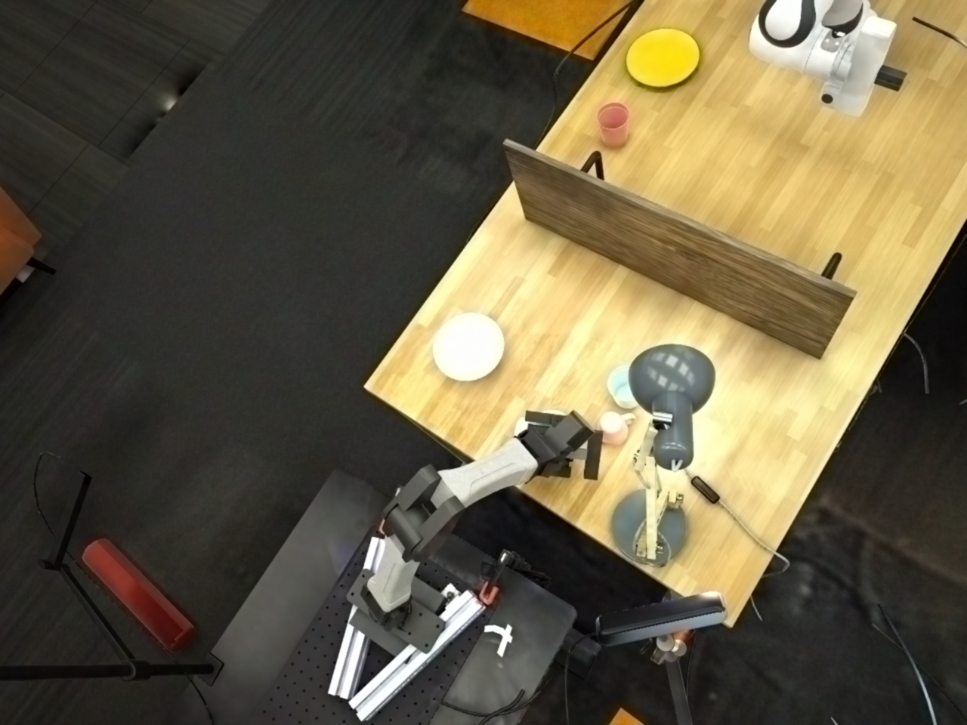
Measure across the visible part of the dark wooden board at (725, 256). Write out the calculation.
Real span: about 71.0 cm
Edge pixels: (504, 151), (845, 313)
Span in the image = sqrt((845 - 504)^2 + (313 - 151)^2) = 378 px
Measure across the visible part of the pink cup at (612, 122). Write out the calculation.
Real span: about 10.1 cm
Edge pixels: (612, 102), (612, 147)
Span in the image = 147 - 102 = 45 px
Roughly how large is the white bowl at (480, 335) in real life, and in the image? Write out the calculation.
Real span: about 15.6 cm
Edge pixels: (436, 363), (500, 331)
Span in the image = sqrt((500 - 436)^2 + (363 - 331)^2) = 72 px
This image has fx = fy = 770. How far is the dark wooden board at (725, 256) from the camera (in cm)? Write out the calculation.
Depth = focal length * real span / span in the image = 770 * 71.0 / 378 = 144.6 cm
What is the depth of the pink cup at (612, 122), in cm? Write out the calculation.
Depth = focal length * real span / span in the image = 770 * 10.1 / 45 = 172.8 cm
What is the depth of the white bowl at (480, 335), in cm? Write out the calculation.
Depth = focal length * real span / span in the image = 770 * 15.6 / 72 = 166.8 cm
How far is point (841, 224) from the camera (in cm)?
163.4
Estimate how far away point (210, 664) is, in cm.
156.4
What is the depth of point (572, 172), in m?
1.478
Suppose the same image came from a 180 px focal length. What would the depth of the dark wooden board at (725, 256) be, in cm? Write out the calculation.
Depth = focal length * real span / span in the image = 180 * 71.0 / 378 = 33.8 cm
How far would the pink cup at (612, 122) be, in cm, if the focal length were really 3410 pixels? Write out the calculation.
Depth = focal length * real span / span in the image = 3410 * 10.1 / 45 = 765.4 cm
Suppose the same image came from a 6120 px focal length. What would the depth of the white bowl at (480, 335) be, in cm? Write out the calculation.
Depth = focal length * real span / span in the image = 6120 * 15.6 / 72 = 1326.0 cm
